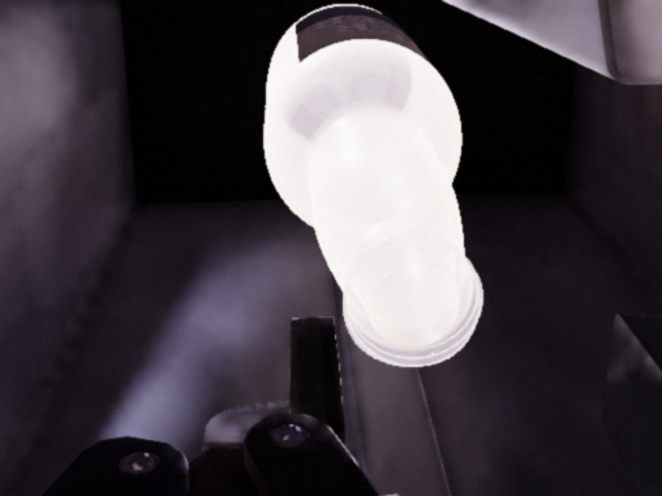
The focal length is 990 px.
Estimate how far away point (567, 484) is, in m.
0.24
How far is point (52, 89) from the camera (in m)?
0.30
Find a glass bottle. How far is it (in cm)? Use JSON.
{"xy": [372, 177], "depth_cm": 21.8}
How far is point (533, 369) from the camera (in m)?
0.29
